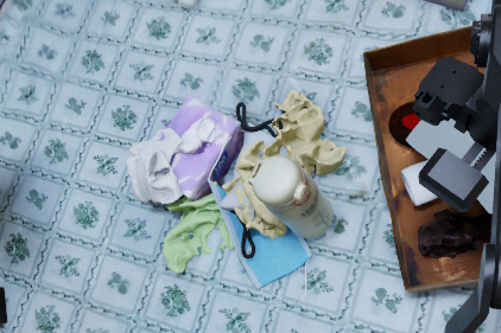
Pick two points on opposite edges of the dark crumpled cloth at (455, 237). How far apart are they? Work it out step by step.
True size ≈ 5.7 cm
Edges: (455, 214), (455, 257)
Apparent size = 257 - 214 = 43 px
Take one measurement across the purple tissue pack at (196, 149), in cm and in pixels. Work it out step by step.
True size ≈ 12.3 cm
Edges: (178, 183), (219, 111)
Apparent size = √((219 - 178)² + (183 - 111)²) = 83 px
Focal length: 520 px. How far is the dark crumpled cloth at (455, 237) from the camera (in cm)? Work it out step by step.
Distance from the camera = focal length · true size / apparent size = 520 · 5.7 / 43 = 68.9 cm
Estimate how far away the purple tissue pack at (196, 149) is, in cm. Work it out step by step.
Distance from the camera = focal length · true size / apparent size = 520 · 12.3 / 83 = 77.1 cm
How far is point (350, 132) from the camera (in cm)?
77.1
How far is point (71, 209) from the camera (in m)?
0.849
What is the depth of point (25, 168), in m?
0.894
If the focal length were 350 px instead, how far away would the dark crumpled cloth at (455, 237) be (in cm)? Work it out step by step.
Distance from the camera = focal length · true size / apparent size = 350 · 5.7 / 43 = 46.4 cm
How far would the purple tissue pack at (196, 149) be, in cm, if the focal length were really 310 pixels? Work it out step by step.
Distance from the camera = focal length · true size / apparent size = 310 · 12.3 / 83 = 45.9 cm
